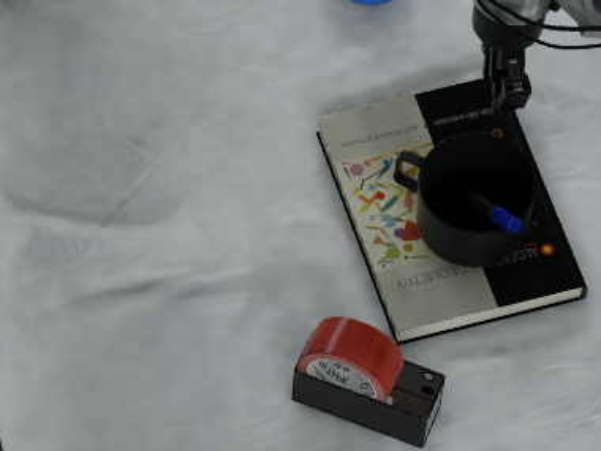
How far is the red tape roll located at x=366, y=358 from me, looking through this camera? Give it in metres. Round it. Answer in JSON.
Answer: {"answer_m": 4.2}
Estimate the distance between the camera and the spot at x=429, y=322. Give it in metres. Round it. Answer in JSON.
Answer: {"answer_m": 4.3}
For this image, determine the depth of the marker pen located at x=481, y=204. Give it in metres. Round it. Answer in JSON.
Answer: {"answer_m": 4.3}
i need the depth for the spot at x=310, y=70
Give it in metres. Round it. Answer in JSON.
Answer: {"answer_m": 4.5}
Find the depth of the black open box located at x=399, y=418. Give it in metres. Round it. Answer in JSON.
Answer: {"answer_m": 4.2}
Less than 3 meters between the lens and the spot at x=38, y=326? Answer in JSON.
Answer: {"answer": false}
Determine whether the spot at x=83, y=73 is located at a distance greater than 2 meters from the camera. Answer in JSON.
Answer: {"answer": true}
